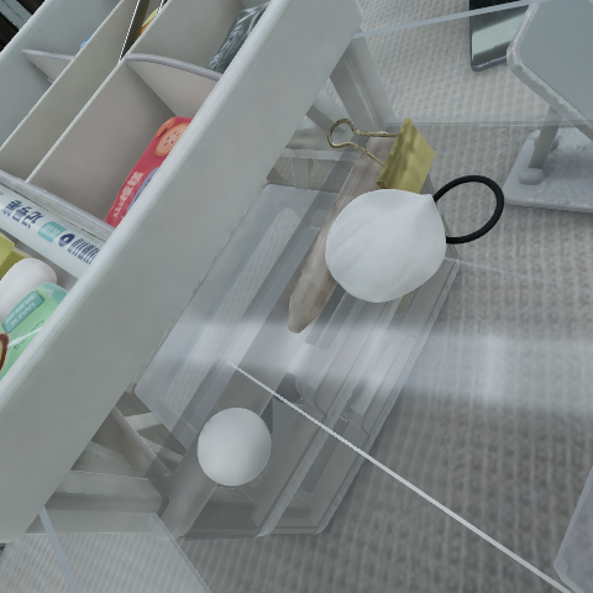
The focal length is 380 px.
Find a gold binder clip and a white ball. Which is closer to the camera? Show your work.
Gold binder clip: pixel (418, 152), depth: about 15.4 cm
White ball: pixel (226, 452), depth: about 11.8 cm
Depths: 11.8 < 15.4
Closer: white ball
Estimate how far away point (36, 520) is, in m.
0.116
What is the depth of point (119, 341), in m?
0.108
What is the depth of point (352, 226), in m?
0.126
